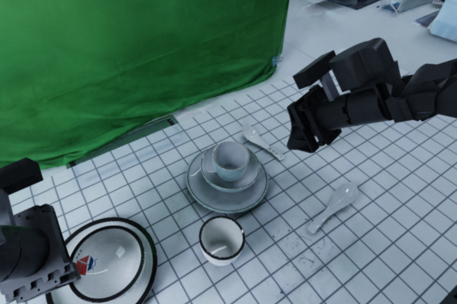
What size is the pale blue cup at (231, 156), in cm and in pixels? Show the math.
Real size: about 8.5 cm
Edge pixels: (231, 140), (231, 181)
Apparent size = 181 - 140 = 41 px
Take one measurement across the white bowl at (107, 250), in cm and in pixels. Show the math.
Real size: about 11.4 cm
Edge pixels: (105, 303), (109, 225)
Apparent size = sqrt((109 - 105)^2 + (303 - 225)^2) = 78 px
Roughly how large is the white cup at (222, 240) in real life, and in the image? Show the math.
Real size: about 7.7 cm
Edge pixels: (204, 222), (238, 256)
Apparent size = sqrt((238 - 204)^2 + (256 - 222)^2) = 48 px
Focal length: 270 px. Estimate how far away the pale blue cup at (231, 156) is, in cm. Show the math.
Depth = focal length * real size / apparent size = 270 * 8.5 / 41 = 56.0 cm
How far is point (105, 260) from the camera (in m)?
0.445
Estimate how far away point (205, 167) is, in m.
0.595
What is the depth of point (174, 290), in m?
0.465
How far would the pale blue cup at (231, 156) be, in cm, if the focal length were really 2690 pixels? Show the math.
Depth = focal length * real size / apparent size = 2690 * 8.5 / 41 = 557.7 cm
